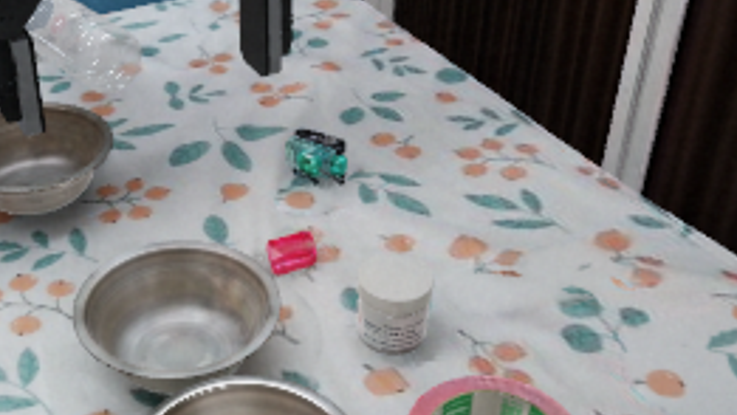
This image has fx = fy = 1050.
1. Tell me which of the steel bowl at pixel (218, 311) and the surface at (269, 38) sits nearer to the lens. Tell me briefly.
The surface at (269, 38) is closest.
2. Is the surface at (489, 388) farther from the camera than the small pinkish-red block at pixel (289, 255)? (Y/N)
N
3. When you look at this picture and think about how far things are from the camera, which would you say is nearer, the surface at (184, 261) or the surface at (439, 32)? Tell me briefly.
The surface at (184, 261) is closest.
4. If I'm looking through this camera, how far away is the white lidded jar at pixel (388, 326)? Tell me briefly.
Estimated at 700 mm.
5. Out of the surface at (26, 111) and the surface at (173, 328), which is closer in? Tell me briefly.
Going with the surface at (26, 111).
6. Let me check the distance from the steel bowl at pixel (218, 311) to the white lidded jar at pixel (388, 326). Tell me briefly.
My estimate is 122 mm.
